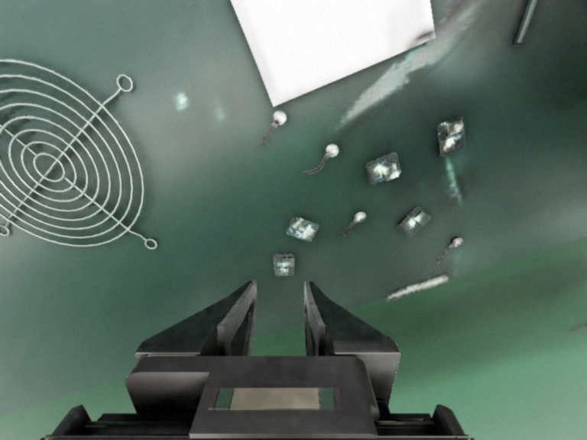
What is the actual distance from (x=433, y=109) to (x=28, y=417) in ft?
1.659

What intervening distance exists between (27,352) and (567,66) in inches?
18.44

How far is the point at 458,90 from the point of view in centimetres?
13.8

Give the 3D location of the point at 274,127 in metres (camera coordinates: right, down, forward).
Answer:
(-0.012, -0.056, 0.147)

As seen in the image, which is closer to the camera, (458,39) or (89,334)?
(458,39)

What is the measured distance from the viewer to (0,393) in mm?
259

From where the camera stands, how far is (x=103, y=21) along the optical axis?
0.125m

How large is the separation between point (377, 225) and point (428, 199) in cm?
3.7

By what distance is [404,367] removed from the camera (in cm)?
24.1

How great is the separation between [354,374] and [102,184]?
0.186 meters

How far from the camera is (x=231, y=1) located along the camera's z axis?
4.68 inches

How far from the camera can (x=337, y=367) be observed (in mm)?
70

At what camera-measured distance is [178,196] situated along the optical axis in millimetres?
165

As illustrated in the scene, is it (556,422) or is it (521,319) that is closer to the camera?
(521,319)

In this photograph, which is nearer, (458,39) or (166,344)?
(166,344)

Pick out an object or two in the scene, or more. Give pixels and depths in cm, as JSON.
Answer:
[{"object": "circuit board", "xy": [287, 269], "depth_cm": 18.6}, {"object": "wire fan guard", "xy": [5, 129], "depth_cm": 14.2}]

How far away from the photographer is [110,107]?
0.142 metres

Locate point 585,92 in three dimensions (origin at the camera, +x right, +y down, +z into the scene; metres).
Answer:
(0.167, -0.073, 0.139)
